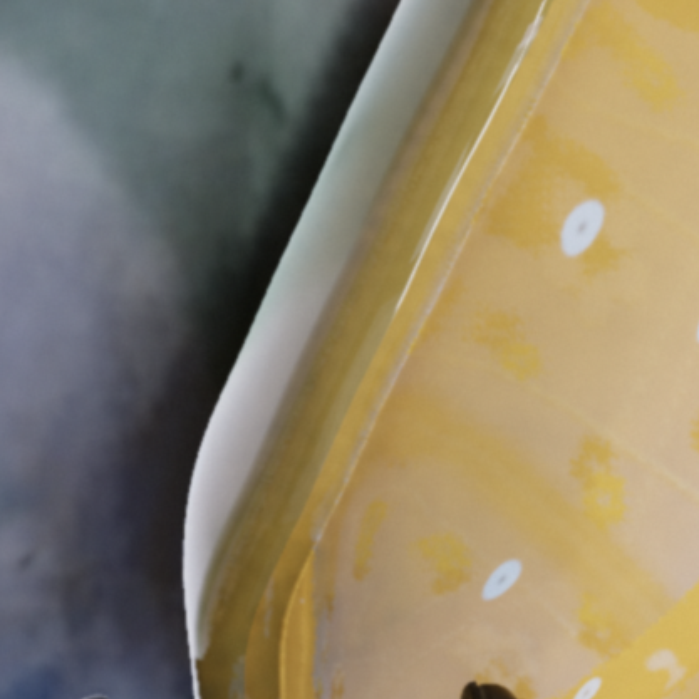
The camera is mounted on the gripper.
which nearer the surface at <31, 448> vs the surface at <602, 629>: the surface at <31, 448>
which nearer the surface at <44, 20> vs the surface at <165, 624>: the surface at <44, 20>
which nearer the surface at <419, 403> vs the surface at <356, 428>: the surface at <356, 428>
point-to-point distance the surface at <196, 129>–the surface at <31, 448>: 2.9 cm
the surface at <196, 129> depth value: 8.4 cm
